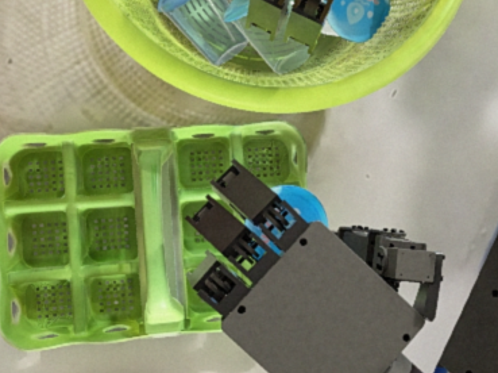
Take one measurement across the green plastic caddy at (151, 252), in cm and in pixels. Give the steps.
True span ≈ 20.0 cm
Edge pixels: (145, 127), (156, 337)
Apparent span = √((156 − 145)² + (337 − 127)²) = 210 px
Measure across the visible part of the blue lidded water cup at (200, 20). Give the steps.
True span ≈ 5.4 cm
Edge pixels: (181, 30), (230, 7)
Apparent span = √((230 − 181)² + (30 − 7)²) = 54 px
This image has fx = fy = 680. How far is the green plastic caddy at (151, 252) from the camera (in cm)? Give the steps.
Distance = focal length × true span ÷ apparent span = 680 × 20.0 ÷ 210 = 64.8 cm
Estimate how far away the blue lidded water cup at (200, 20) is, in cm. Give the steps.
Distance = focal length × true span ÷ apparent span = 680 × 5.4 ÷ 54 = 68.0 cm
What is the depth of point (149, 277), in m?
0.574
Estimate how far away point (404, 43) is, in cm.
58.0
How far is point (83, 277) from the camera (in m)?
0.652
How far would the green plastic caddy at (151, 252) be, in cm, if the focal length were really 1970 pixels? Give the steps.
Distance = focal length × true span ÷ apparent span = 1970 × 20.0 ÷ 210 = 187.6 cm
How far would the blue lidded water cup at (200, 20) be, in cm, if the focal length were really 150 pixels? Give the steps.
Distance = focal length × true span ÷ apparent span = 150 × 5.4 ÷ 54 = 15.0 cm
